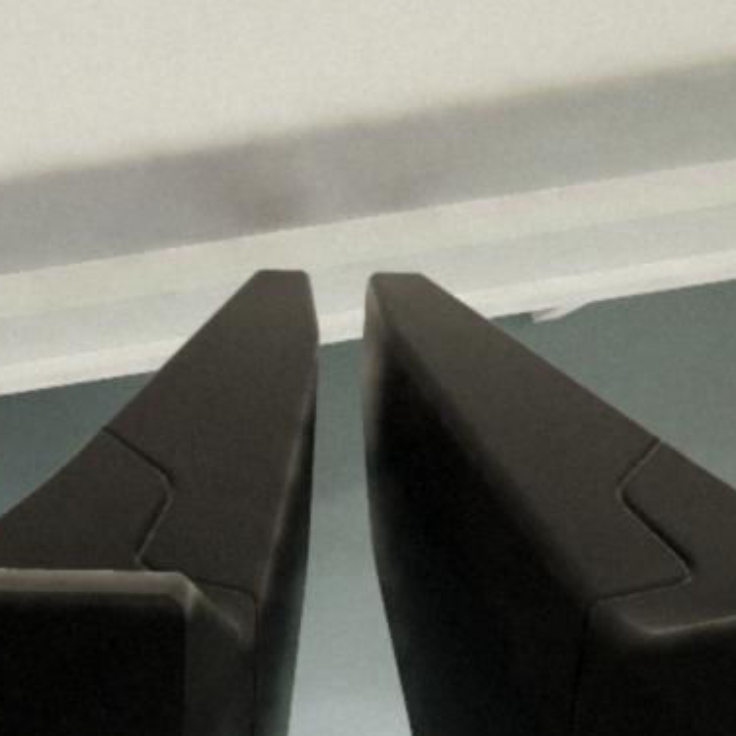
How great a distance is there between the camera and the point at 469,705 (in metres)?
0.08

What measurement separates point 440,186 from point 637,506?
32 mm

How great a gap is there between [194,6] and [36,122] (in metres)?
0.01

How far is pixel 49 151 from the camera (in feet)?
0.24

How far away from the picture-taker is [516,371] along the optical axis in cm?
9.1

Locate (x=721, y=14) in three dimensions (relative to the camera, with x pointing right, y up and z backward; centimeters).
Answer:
(1.8, 1.8, -7.5)

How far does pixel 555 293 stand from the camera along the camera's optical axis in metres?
0.20

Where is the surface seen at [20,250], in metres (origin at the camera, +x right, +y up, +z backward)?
(-0.023, 0.008, -0.095)

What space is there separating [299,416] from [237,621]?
0.081 feet

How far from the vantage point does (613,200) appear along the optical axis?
12.7cm

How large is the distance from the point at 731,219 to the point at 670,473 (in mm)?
74

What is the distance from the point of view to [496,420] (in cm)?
8.3

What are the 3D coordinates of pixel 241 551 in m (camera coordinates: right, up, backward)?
(-0.006, -0.008, -0.066)

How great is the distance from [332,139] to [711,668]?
0.117 feet

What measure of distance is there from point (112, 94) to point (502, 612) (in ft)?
0.11

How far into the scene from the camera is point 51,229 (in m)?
0.09

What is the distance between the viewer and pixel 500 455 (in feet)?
0.26

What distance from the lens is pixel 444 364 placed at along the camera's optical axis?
0.09 meters
